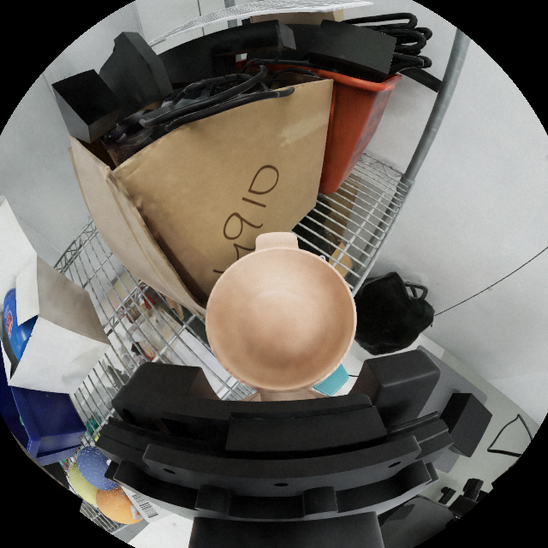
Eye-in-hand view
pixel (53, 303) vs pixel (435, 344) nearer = Pixel (53, 303)
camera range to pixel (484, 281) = 0.44m
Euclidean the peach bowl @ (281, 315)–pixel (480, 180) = 0.53m
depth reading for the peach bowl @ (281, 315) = 0.21m
